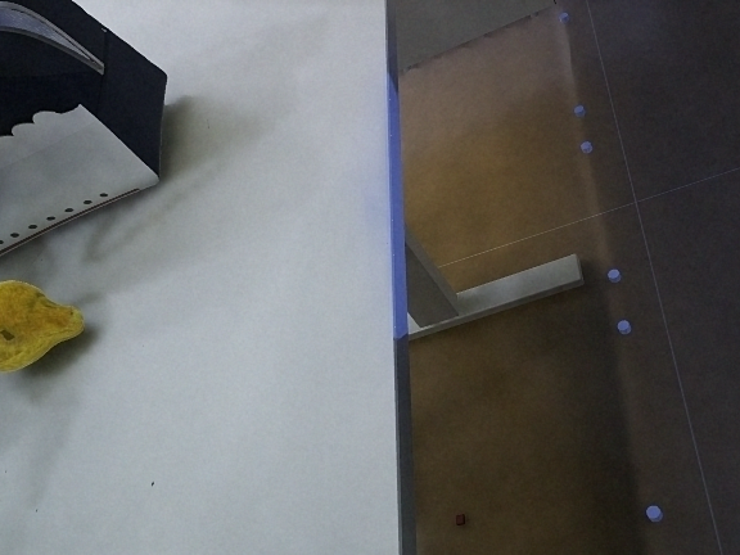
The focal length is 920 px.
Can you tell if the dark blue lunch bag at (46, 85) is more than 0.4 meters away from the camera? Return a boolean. true
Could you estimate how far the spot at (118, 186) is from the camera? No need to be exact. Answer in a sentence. The spot at (118, 186) sits about 0.83 meters away.
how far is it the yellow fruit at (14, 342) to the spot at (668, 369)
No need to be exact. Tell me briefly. About 0.96 meters.
